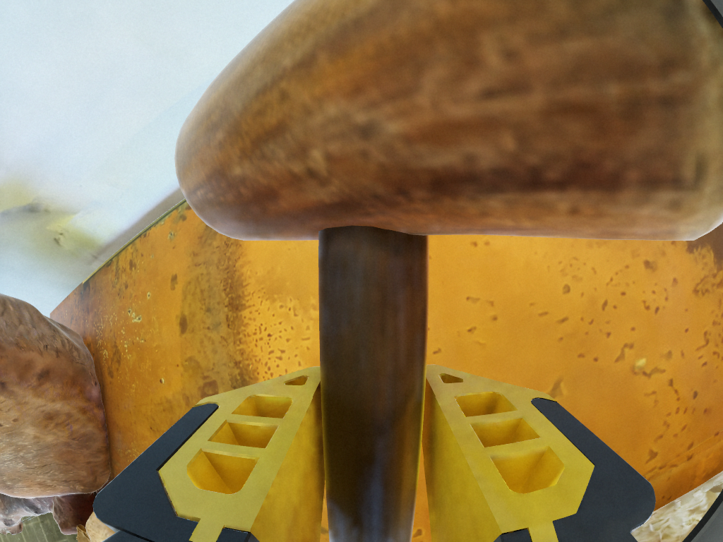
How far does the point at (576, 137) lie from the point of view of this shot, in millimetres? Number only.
25
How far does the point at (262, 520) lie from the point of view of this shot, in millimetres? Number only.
35
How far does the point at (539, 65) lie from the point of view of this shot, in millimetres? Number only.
22
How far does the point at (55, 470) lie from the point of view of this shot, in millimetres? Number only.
290
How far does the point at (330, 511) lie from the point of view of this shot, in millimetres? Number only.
77
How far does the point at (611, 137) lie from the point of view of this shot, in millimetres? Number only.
22
